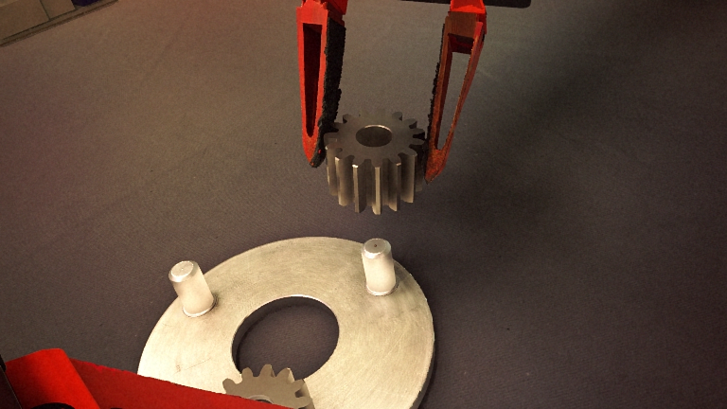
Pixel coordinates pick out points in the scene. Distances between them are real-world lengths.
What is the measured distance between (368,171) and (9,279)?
245mm

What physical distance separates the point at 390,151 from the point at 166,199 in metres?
0.210

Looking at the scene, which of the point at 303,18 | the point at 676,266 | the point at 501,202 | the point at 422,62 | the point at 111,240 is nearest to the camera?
the point at 303,18

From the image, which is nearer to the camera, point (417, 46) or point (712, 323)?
point (712, 323)

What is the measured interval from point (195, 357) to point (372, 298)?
86 mm

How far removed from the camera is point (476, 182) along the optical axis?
33.6 centimetres

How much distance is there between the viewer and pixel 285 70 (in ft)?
1.657

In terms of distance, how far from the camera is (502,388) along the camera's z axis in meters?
0.226

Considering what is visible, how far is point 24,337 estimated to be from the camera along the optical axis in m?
0.286

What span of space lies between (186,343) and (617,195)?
0.244 meters

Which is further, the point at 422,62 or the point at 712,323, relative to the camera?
the point at 422,62

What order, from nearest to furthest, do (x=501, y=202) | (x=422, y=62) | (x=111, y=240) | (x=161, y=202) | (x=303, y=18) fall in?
(x=303, y=18), (x=501, y=202), (x=111, y=240), (x=161, y=202), (x=422, y=62)

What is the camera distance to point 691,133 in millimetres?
346

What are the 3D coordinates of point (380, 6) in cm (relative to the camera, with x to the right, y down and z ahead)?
(1.8, -22.1, 60.5)

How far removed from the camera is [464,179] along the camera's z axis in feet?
1.116

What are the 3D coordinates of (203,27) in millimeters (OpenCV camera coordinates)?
(-186, -204, 629)

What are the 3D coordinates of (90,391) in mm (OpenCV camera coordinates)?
(-35, 24, 70)

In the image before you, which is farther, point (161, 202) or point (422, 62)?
point (422, 62)

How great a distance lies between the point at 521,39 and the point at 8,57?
58.1 cm

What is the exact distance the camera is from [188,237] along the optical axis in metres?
0.333

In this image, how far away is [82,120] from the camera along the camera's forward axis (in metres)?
0.480

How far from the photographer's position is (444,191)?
0.333 meters

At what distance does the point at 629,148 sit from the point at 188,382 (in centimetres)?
28.8
